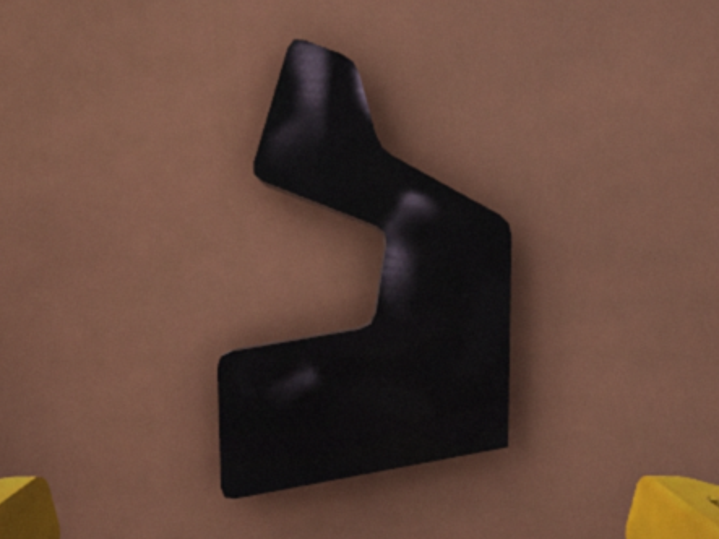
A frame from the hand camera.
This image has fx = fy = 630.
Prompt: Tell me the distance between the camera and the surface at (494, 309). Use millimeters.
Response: 135 millimeters.

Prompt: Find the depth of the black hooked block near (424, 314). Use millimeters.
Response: 135 millimeters.

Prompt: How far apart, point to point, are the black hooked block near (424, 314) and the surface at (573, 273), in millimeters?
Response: 38 millimeters.

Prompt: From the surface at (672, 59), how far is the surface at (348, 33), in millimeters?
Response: 75 millimeters.

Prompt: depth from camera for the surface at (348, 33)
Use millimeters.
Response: 145 millimeters.

